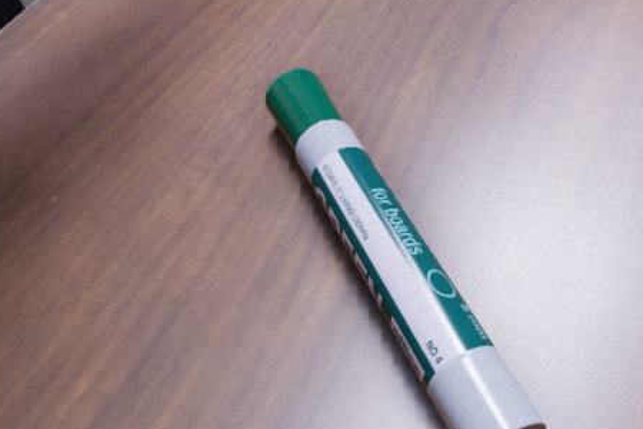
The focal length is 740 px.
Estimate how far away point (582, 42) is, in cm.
23.4
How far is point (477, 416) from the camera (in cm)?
14.4
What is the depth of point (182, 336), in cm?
18.4
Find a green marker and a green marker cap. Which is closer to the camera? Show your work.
Green marker: at (362, 198), depth ~ 18.3 cm
Green marker cap: at (302, 97), depth ~ 21.1 cm
Depths: 18.3 < 21.1
Closer: green marker
